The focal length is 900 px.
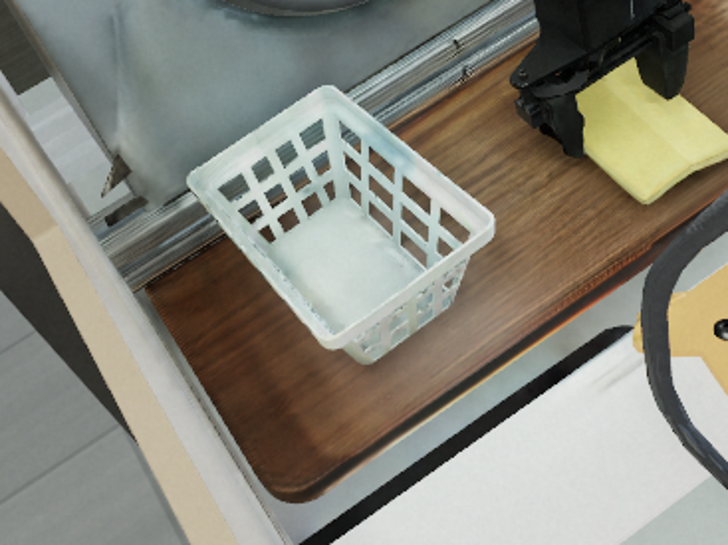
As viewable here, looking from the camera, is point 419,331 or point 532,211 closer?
point 419,331

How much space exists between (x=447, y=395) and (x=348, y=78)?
20.1 centimetres

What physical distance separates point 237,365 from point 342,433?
0.244ft

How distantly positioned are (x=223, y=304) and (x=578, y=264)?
0.641ft

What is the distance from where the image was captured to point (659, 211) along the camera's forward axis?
18.98 inches

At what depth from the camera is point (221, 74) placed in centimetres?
47.6

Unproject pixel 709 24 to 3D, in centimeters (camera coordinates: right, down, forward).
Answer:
(21.0, -15.1, 55.8)

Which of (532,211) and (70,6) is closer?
(70,6)

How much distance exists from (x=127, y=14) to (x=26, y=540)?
4.030 feet

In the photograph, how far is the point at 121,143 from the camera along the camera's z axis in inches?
18.42

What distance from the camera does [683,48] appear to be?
1.535 feet

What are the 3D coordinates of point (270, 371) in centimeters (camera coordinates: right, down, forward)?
(-5.0, 5.2, 47.2)

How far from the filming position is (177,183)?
1.657 ft

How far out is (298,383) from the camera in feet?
1.522

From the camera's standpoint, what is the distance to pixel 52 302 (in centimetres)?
31.5

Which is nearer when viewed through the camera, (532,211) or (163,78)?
(163,78)

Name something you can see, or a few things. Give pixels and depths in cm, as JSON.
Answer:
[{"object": "white basket", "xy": [364, 296], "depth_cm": 48.6}]

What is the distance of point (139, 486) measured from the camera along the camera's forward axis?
144.6cm
